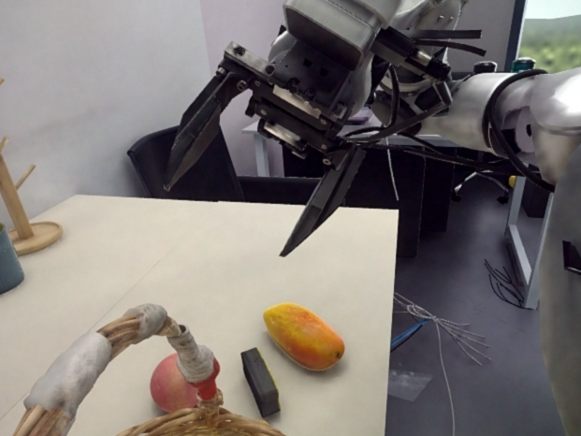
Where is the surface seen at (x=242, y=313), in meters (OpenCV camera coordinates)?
(-0.067, 0.134, 0.559)

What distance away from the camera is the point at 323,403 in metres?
0.421

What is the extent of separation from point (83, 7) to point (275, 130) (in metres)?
1.029

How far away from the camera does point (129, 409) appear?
430 millimetres

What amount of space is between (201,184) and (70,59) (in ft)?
1.796

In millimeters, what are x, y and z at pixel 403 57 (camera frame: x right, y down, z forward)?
(50, -71, 178)

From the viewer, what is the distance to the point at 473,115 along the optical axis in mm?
331

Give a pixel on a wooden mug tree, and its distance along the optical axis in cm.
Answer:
(25, 239), 78.7 cm

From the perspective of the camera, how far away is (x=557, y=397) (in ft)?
0.647

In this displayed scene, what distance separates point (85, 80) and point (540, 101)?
1.063m

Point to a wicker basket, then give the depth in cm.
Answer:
(88, 353), 14.0 cm

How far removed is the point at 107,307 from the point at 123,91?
0.791 m

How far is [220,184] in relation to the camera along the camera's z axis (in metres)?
1.440

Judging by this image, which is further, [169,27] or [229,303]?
[169,27]

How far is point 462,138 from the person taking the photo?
358 mm

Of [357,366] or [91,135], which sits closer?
[357,366]

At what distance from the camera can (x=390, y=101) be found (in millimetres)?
395

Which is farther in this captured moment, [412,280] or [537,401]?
[412,280]

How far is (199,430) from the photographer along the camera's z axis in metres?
0.307
